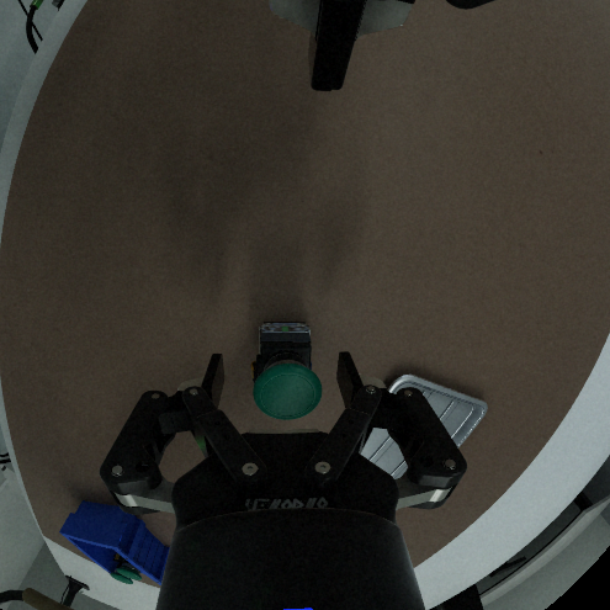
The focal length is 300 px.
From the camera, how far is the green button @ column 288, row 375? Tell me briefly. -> Estimated at 16.1 centimeters.
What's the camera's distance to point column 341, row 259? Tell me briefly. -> Estimated at 22.5 centimeters.
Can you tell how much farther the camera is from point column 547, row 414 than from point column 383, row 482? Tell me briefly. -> About 23.4 centimeters further away.
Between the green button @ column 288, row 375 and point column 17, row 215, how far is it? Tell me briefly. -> I'd say 28.8 centimeters.
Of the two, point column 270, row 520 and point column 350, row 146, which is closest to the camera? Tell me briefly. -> Point column 270, row 520 is nearer.
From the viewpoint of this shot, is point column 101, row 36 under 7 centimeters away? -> Nope
